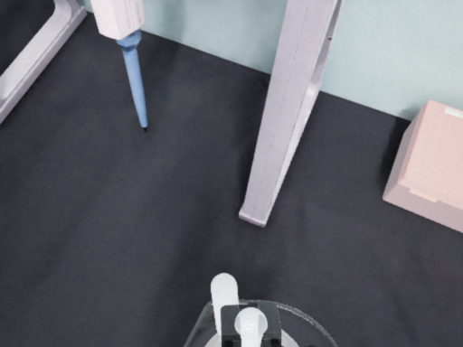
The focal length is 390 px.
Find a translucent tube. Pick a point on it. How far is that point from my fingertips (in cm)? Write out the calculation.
Where the fingertips would meet: at (248, 319), depth ≈ 17.4 cm
Translucent tube: at (250, 332), depth ≈ 15.2 cm
Forward = object depth - fingertip depth = 15.2 - 17.4 = -2.2 cm
Right of the fingertips ≈ 0.0 cm
Down from the fingertips ≈ -0.3 cm
Distance = √(forward² + right² + down²) = √((-2.2)² + 0.0² + (-0.3)²) = 2.2 cm
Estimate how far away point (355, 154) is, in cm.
38.0
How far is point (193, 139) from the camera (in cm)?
38.6
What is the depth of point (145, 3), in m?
0.410
